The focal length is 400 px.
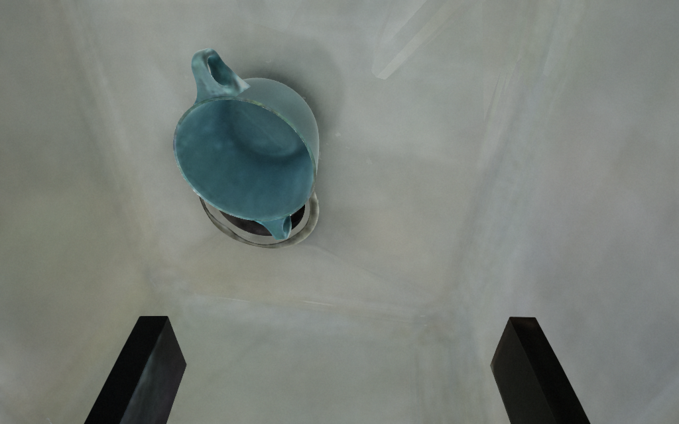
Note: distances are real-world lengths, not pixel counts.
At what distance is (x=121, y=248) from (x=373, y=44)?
294 mm

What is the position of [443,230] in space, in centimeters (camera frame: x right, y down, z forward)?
(9.2, 1.6, 35.3)

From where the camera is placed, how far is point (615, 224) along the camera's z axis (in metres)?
0.180

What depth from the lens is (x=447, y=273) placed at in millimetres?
383

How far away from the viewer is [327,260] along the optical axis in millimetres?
403

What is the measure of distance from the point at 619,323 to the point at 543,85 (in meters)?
0.152

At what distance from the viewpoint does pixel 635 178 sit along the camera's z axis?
16.9cm

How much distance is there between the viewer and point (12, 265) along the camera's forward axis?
27.1 cm

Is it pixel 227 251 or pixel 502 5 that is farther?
pixel 227 251

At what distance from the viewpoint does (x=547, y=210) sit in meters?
0.245

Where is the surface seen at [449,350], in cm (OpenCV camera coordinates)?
(10.8, 13.6, 39.1)

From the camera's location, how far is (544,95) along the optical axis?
0.254 meters

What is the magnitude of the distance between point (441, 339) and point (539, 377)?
0.337m

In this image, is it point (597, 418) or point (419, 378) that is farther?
point (419, 378)

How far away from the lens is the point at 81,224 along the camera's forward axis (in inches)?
12.82

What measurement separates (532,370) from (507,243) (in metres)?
0.235

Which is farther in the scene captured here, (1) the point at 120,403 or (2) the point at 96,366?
(2) the point at 96,366
